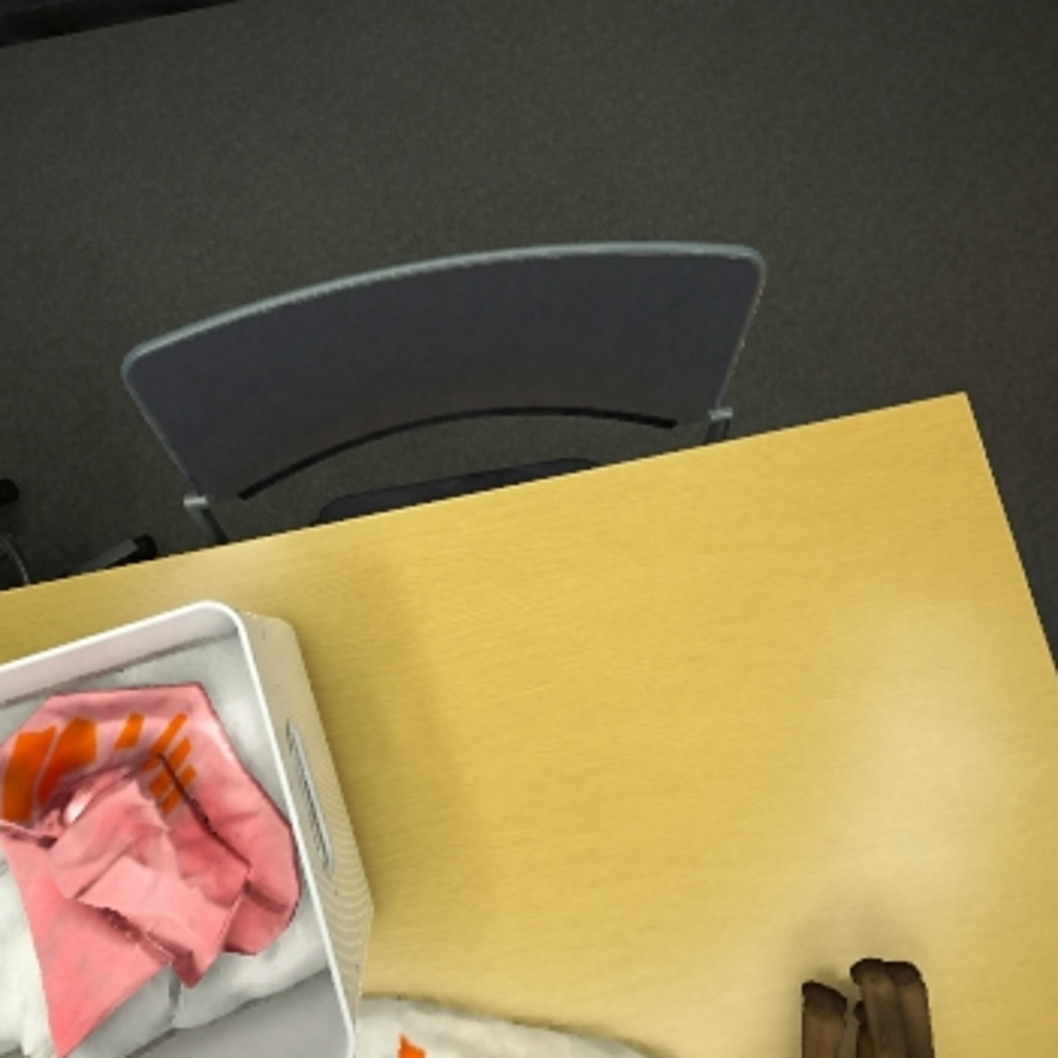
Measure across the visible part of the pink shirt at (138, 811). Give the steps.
Actual span ≈ 20.9 cm
Edges: (105, 690), (185, 985)
Apparent span = sqrt((185 - 105)^2 + (985 - 690)^2) = 306 px
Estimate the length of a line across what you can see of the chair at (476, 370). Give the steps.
Actual span ≈ 48.3 cm
Edges: (157, 437), (756, 312)
Apparent span = sqrt((756 - 157)^2 + (437 - 312)^2) = 612 px
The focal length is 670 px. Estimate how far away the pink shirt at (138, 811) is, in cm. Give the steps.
Depth = focal length * actual span / apparent span = 670 * 20.9 / 306 = 45.8 cm
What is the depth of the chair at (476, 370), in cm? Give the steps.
Depth = focal length * actual span / apparent span = 670 * 48.3 / 612 = 52.9 cm
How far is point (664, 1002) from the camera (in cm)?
53.2
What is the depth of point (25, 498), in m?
1.63
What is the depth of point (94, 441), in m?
1.65
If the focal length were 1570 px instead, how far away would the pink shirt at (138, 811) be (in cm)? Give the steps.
Depth = focal length * actual span / apparent span = 1570 * 20.9 / 306 = 107.2 cm
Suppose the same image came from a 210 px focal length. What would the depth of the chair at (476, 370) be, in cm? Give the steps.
Depth = focal length * actual span / apparent span = 210 * 48.3 / 612 = 16.6 cm
